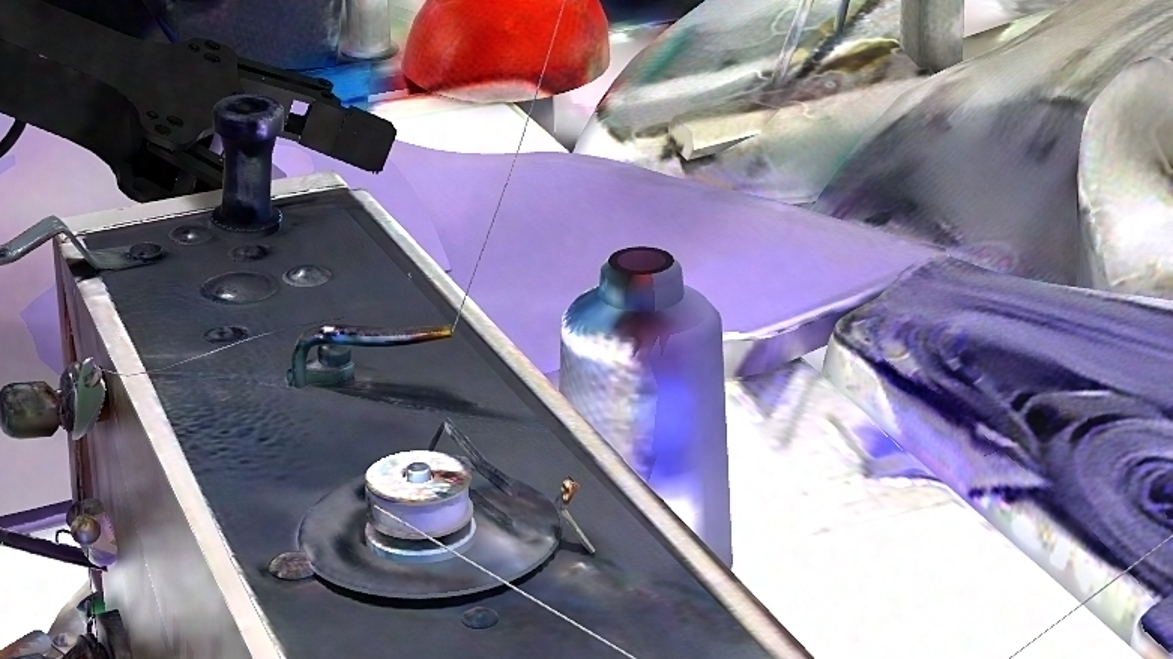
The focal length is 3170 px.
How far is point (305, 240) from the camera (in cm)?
81.1
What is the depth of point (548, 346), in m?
1.216
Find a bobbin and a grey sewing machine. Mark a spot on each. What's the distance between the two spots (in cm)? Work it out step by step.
Bobbin: pixel (419, 508), depth ~ 65.3 cm
Grey sewing machine: pixel (239, 454), depth ~ 70.9 cm
Difference across the image ~ 4.5 cm
Depth difference = 70.9 - 65.3 = 5.6 cm
Total distance = sqrt(difference across the image**2 + depth difference**2) = sqrt(4.5**2 + 5.6**2) = 7.2 cm
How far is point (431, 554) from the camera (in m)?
0.656
